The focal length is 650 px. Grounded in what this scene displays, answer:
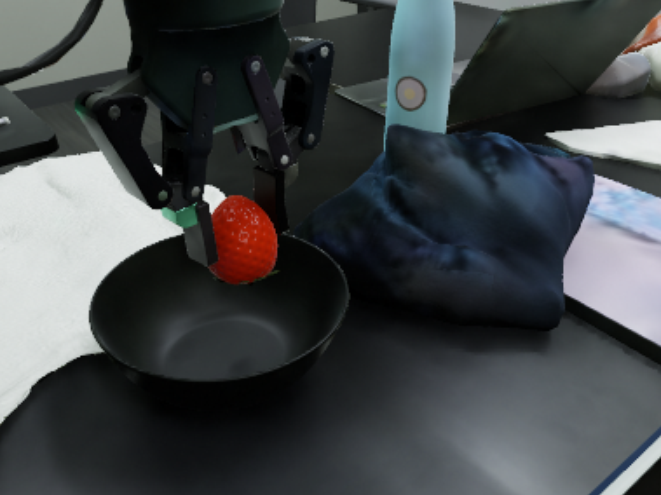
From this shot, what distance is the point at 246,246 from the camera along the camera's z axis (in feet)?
1.142

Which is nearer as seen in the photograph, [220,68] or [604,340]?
[220,68]

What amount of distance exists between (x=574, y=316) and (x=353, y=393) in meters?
0.196

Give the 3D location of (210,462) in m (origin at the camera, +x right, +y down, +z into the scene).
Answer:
(-0.073, 0.130, 0.395)

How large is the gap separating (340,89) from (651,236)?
51.6 cm

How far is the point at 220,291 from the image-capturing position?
0.509 meters

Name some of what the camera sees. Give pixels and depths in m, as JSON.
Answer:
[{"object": "white paper", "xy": [642, 140], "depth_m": 0.802}, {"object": "open laptop", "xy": [555, 39], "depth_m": 0.770}, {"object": "dark blue cloth", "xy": [483, 218], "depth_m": 0.486}]

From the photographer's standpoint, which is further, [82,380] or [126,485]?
[82,380]

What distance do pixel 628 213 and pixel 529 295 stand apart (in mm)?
221

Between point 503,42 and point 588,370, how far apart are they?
0.404m

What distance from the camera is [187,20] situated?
10.62 inches

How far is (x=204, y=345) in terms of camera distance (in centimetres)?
47.7

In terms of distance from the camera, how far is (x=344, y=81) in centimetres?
102.5

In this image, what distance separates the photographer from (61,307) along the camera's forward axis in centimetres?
50.8

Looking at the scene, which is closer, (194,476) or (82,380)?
(194,476)

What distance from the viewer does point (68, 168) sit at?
0.709 meters

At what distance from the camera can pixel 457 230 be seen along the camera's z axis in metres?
0.486

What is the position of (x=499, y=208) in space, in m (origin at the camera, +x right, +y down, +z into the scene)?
(0.126, -0.029, 0.486)
